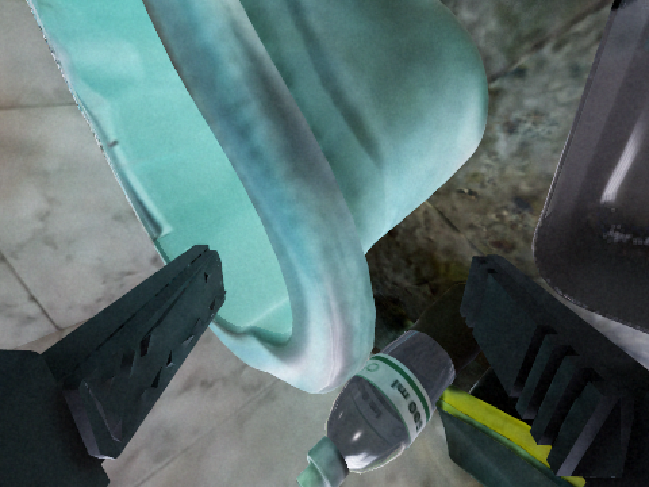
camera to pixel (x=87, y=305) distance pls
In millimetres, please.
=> 500
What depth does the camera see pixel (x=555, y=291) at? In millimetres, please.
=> 234
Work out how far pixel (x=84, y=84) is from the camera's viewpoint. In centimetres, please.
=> 34.6
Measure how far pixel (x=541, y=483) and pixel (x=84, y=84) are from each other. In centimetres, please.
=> 55.6
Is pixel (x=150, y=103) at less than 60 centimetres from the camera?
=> Yes.
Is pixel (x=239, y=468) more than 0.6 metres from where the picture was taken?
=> No.
